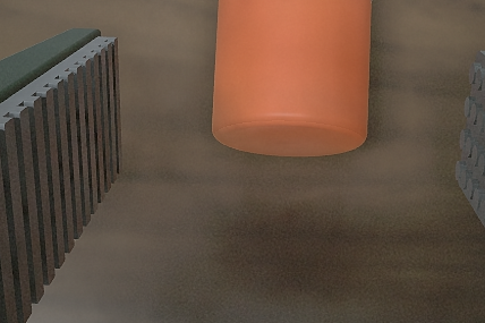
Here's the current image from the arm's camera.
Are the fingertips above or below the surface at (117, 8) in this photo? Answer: Below.
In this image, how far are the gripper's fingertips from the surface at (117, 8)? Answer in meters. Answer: ~0.050m.
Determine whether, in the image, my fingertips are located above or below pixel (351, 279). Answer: Above.
